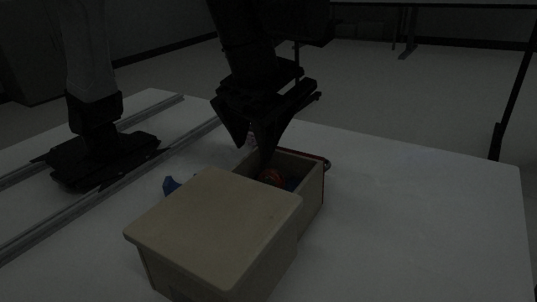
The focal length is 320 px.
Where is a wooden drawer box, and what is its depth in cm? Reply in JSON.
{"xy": [214, 255], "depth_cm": 31.0}
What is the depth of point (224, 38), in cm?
33.9
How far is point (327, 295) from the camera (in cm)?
38.1
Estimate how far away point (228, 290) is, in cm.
27.7
